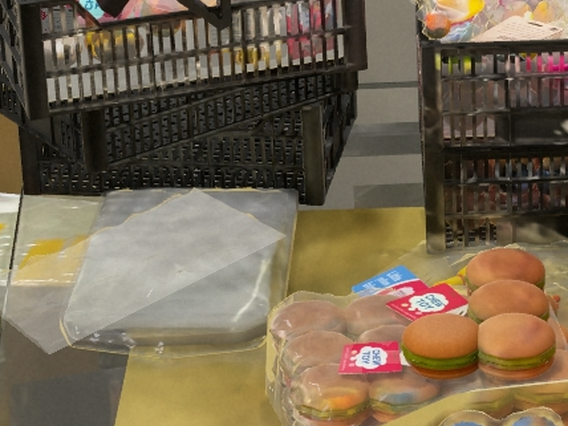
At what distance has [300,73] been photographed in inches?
143.23

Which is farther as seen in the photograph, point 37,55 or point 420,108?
point 420,108

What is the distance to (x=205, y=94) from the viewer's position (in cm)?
393.3

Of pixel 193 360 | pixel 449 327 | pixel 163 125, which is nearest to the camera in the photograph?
pixel 449 327

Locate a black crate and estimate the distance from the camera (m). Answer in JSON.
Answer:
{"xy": [19, 13], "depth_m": 3.518}

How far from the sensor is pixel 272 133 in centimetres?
405.1

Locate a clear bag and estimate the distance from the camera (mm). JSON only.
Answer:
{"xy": [45, 301], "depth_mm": 3807}

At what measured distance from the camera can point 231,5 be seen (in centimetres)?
357.7

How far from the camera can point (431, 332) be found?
3463 mm

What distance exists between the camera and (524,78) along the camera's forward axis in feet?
12.596

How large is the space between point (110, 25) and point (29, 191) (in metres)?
0.634

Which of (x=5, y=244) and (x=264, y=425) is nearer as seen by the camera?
(x=264, y=425)

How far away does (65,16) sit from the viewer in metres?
3.548

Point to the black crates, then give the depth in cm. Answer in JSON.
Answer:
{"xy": [552, 219], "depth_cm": 392.7}

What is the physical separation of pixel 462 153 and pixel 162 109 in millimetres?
361

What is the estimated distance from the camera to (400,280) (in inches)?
149.16

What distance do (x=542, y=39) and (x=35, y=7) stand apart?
0.650 m

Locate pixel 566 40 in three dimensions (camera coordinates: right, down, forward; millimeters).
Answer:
(329, -201, 3820)

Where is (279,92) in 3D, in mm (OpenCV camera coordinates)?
(-6, -148, 3997)

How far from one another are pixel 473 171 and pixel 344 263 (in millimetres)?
189
